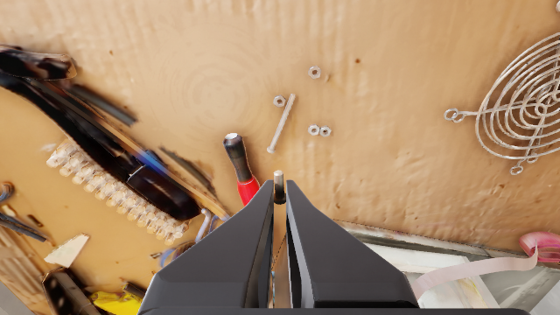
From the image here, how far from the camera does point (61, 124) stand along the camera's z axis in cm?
18.1

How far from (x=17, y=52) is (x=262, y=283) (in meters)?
0.181

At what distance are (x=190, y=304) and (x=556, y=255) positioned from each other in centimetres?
32.9

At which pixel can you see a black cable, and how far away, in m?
(38, 83), 0.168 m

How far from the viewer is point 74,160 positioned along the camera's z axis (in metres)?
0.188

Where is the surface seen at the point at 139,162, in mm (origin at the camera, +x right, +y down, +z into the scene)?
(-97, 3, 203)

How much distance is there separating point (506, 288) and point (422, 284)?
0.174 metres

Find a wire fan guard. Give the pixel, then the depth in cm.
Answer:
(486, 148), 19.4 cm

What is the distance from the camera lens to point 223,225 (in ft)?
0.262

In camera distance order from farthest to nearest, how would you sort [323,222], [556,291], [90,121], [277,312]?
[556,291] → [90,121] → [323,222] → [277,312]

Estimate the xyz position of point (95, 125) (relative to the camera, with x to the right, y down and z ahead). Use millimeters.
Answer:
(-115, -20, 183)

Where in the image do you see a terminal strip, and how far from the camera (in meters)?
[92, 176], 0.203 meters

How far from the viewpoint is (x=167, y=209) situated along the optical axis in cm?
22.0

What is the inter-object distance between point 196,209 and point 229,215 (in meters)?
0.026

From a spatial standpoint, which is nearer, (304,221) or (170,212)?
(304,221)

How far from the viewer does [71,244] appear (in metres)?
0.250

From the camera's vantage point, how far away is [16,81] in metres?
0.170

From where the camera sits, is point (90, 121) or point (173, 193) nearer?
point (90, 121)

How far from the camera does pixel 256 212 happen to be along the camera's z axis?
0.089 metres

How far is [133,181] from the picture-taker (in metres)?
0.205
